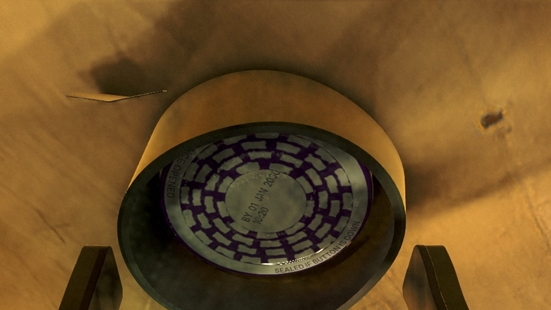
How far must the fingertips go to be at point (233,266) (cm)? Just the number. 3.0
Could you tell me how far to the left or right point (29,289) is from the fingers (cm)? 8.9 left
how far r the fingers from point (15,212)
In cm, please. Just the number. 8.7
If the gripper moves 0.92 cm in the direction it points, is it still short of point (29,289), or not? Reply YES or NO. YES
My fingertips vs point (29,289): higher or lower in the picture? higher
